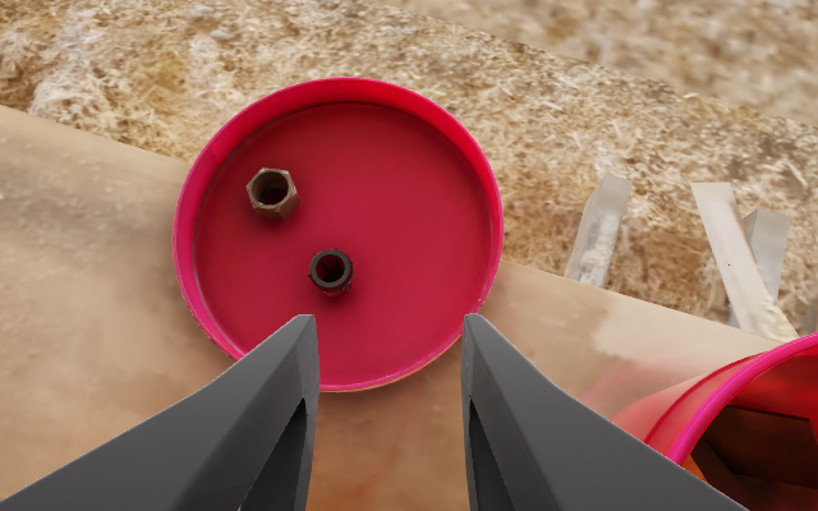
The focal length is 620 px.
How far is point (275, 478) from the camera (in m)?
0.091
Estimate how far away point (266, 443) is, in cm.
7.4
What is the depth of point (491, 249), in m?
0.234
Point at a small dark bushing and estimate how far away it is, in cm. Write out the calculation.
Pixel: (321, 266)
Opposite edges: (331, 249), (331, 296)
Size in the image = 296 - 249 = 47 px
True size ≈ 1.6 cm
Distance from the camera = focal length · true size / size in the image = 620 · 1.6 / 47 = 21.1 cm
